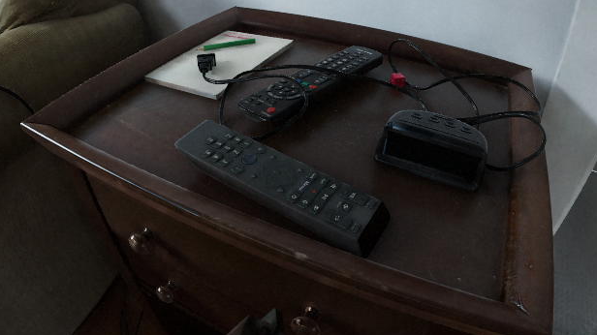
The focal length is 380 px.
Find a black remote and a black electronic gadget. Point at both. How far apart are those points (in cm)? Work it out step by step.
Black remote: at (284, 96), depth ≈ 37.3 cm
Black electronic gadget: at (431, 140), depth ≈ 30.0 cm
Difference in the image plane ≈ 13.6 cm
Depth difference = 37.3 − 30.0 = 7.3 cm
Total distance = √(difference in the image plane² + depth difference²) = √(13.6² + 7.3²) = 15.4 cm
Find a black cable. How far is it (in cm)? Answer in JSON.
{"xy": [478, 117], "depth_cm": 35.3}
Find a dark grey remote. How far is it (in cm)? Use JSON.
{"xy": [346, 207], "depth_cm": 26.4}
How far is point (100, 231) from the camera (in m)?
0.432
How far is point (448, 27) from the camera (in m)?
0.536
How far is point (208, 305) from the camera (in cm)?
40.9
